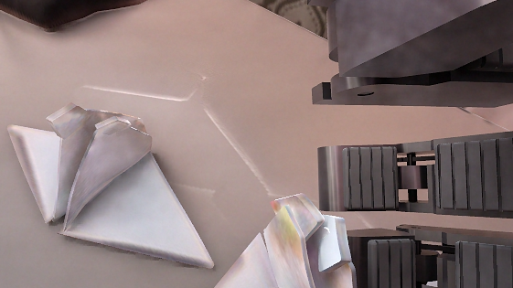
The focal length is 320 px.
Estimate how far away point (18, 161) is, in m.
0.174
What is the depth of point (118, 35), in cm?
26.2
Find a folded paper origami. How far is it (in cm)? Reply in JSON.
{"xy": [61, 174], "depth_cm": 14.4}
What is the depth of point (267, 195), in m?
0.193
